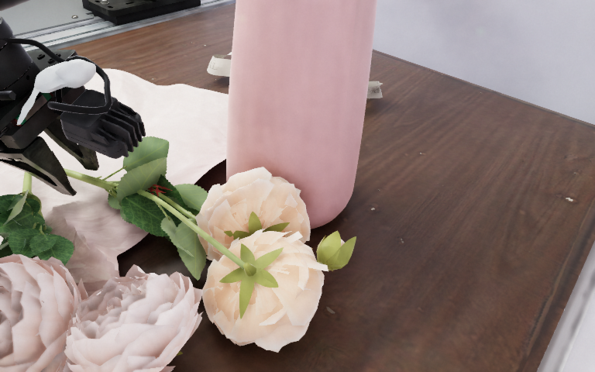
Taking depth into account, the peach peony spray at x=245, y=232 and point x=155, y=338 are 4.7 in apart.
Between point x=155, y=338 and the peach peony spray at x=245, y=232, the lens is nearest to point x=155, y=338.
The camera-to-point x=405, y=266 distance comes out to 16.7 in.
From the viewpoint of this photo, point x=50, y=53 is 14.1 in away.
